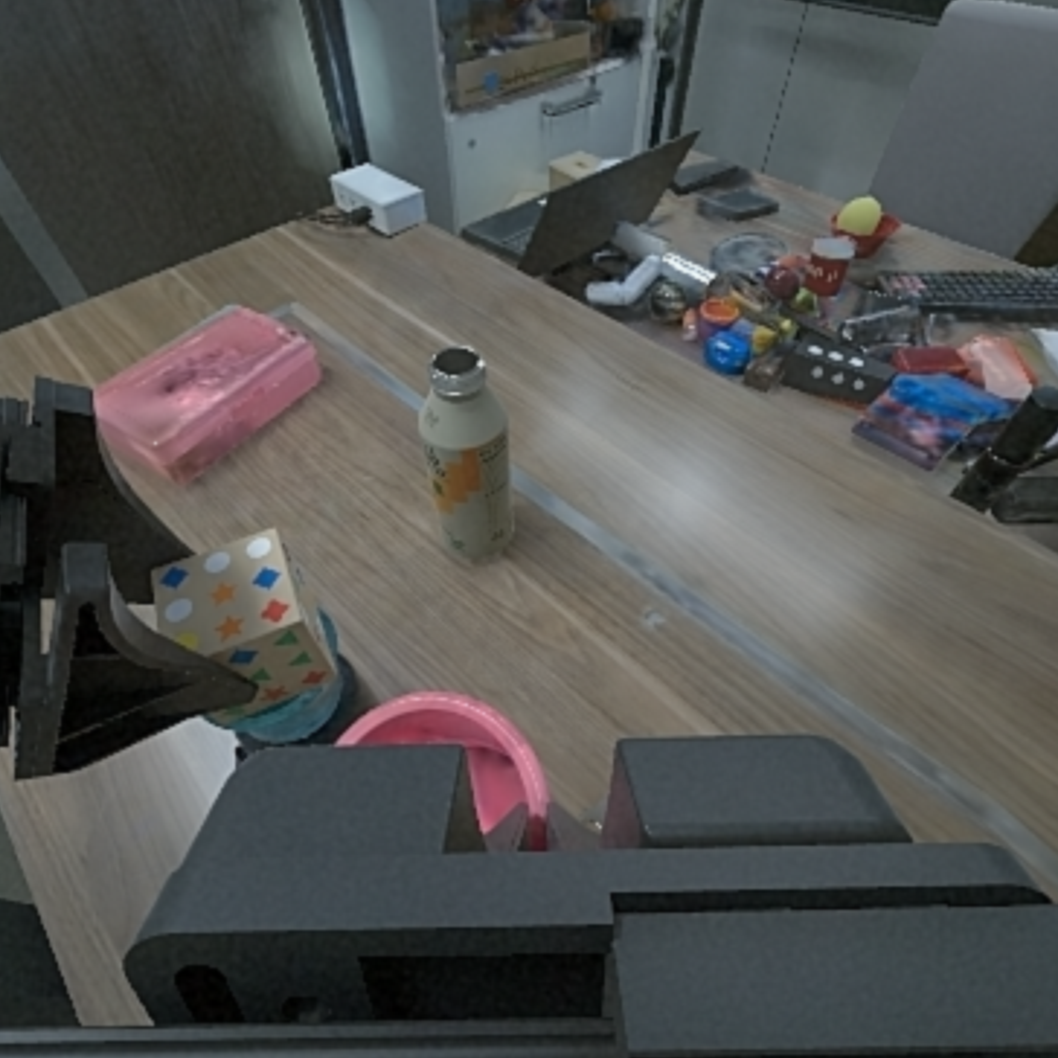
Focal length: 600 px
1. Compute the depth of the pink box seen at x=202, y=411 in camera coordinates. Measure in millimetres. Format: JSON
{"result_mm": 573}
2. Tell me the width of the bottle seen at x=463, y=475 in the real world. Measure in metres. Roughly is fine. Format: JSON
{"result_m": 0.06}
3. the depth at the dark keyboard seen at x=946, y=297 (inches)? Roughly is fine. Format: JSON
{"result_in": 37}
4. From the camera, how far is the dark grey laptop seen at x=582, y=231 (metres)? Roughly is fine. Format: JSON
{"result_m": 0.97}
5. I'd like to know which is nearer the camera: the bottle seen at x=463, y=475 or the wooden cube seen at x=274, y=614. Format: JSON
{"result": "wooden cube"}
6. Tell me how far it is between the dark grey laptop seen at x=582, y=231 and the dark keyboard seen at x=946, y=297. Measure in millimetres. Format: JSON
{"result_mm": 575}
